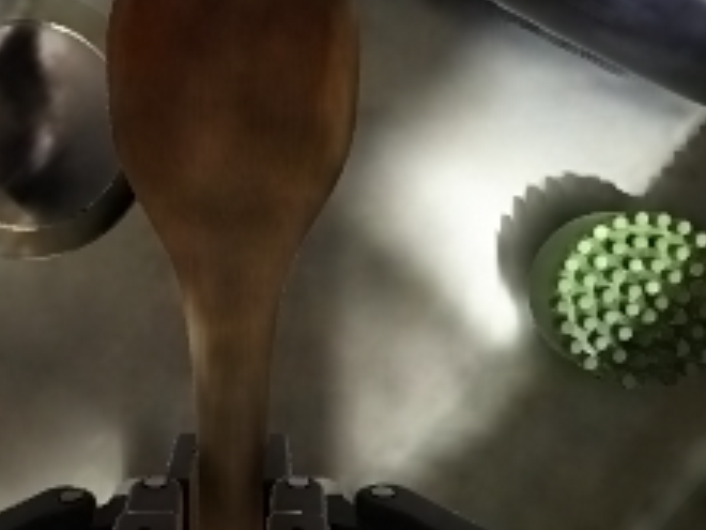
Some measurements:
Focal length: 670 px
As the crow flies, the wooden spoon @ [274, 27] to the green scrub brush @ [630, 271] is 15.0 centimetres.
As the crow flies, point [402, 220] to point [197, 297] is 11.1 centimetres.
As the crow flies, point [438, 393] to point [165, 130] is 15.5 centimetres.
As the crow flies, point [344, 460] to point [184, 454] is 10.5 centimetres.
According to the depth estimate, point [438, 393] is 27.4 centimetres from the camera.
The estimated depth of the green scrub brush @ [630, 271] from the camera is 24.8 centimetres.
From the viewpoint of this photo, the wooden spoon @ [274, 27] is 17.5 centimetres away.
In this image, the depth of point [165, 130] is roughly 17.5 centimetres.
